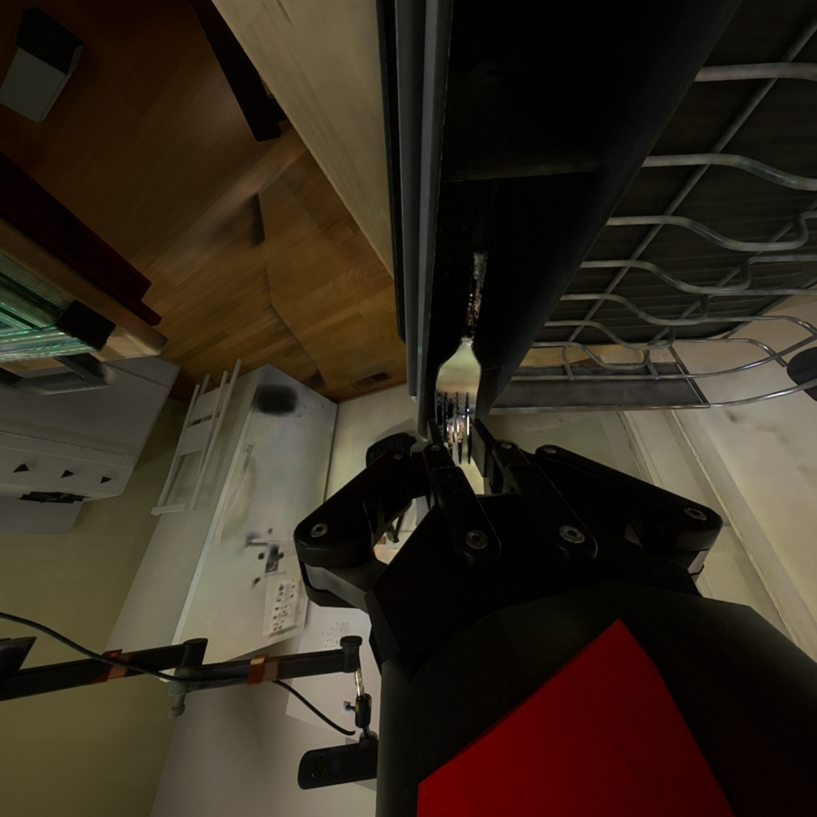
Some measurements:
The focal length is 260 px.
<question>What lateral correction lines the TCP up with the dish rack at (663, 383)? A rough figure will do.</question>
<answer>25 cm to the right.</answer>
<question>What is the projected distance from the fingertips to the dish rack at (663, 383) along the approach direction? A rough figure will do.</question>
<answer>Something like 11 cm.</answer>
